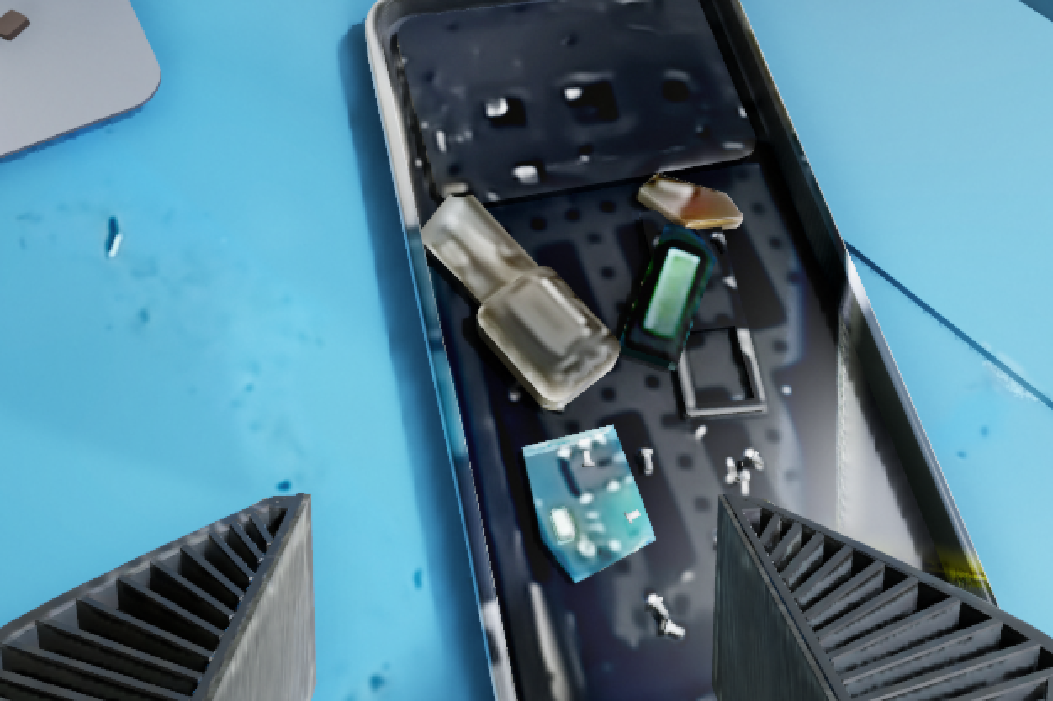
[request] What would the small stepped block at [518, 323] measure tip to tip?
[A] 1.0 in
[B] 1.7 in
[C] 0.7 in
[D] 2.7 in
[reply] [B] 1.7 in
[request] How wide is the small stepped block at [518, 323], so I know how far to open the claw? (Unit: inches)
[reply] 0.7 in.
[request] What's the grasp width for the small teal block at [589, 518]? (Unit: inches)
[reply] 0.7 in.
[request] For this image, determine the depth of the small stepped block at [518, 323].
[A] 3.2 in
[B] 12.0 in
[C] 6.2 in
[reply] [C] 6.2 in
